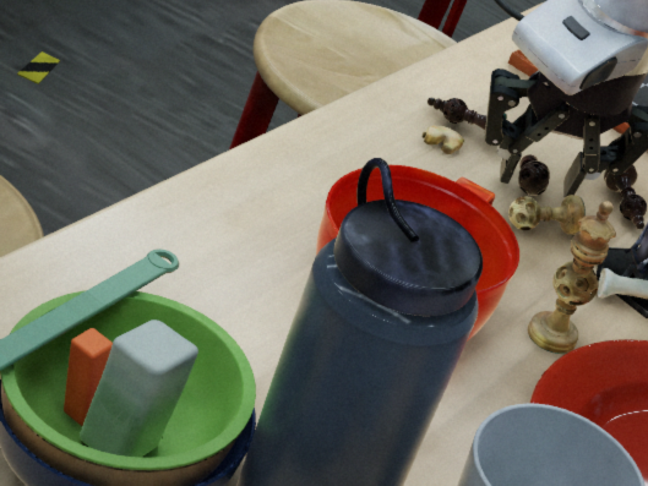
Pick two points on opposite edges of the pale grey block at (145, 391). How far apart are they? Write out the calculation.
Actual size ≈ 4.6 cm
Edge pixels: (101, 375), (177, 403)
Size in pixels = sqrt((177 - 101)^2 + (403 - 375)^2) = 81 px
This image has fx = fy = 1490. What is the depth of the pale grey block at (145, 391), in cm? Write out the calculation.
Distance from the camera = focal length * actual size / size in pixels = 1490 * 4.6 / 81 = 84.6 cm
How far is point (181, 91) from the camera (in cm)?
306.1
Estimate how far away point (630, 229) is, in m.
1.24
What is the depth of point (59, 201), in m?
2.66
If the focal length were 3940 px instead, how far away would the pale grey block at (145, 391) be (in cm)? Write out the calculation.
Distance from the camera = focal length * actual size / size in pixels = 3940 * 4.6 / 81 = 223.8 cm
